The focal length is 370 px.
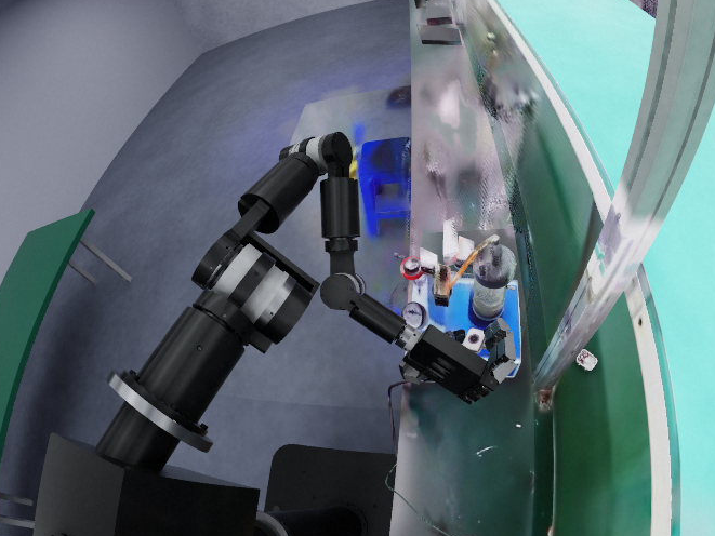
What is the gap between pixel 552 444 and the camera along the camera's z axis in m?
0.687

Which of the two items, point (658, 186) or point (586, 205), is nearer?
point (658, 186)

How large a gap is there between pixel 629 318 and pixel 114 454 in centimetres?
111.9

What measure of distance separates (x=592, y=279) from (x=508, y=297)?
40.8cm

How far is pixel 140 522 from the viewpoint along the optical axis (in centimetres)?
26.3

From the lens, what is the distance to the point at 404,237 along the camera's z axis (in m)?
2.112

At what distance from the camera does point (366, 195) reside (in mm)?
1940

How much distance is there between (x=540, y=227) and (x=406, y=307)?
1.954ft

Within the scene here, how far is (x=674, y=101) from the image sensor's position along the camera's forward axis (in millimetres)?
166

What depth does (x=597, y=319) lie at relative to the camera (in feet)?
1.407

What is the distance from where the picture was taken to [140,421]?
352mm

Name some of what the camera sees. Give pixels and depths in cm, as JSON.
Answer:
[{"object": "blue stool", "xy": [376, 168], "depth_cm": 181.7}, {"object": "grey metal post", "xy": [675, 117], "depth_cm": 17.5}]

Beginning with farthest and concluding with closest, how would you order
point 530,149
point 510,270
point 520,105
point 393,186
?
point 393,186 > point 520,105 > point 530,149 > point 510,270

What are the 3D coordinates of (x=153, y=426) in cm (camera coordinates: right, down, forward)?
(-24.2, 18.5, 35.7)

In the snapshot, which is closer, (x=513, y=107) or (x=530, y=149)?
(x=530, y=149)

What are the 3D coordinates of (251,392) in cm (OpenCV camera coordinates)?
(-56.3, 66.0, 180.9)

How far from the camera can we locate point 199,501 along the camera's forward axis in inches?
14.01

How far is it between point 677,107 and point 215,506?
2.053 ft
